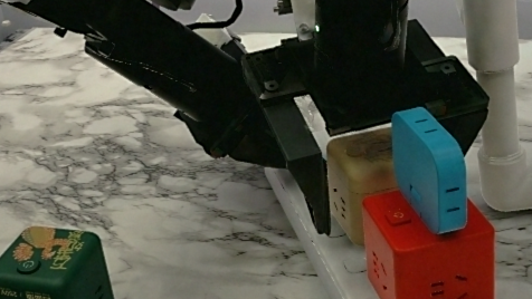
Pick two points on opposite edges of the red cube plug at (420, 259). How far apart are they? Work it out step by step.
True size: about 8.1 cm
Endpoints: (366, 264), (495, 254)
Apparent size = sqrt((495 - 366)^2 + (264 - 254)^2) = 129 px
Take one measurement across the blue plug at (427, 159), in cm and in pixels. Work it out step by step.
True size: about 7.2 cm
Endpoints: (417, 108), (443, 231)
Apparent size = sqrt((443 - 417)^2 + (231 - 108)^2) = 126 px
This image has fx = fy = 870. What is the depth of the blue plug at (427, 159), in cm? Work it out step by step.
Distance from the camera = focal length * true size / apparent size = 870 * 7.2 / 126 = 49.7 cm
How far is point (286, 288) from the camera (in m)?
0.603
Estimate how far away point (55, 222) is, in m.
0.728
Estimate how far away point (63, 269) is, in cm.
51.0
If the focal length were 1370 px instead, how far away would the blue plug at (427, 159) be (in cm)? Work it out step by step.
Distance from the camera = focal length * true size / apparent size = 1370 * 7.2 / 126 = 78.3 cm
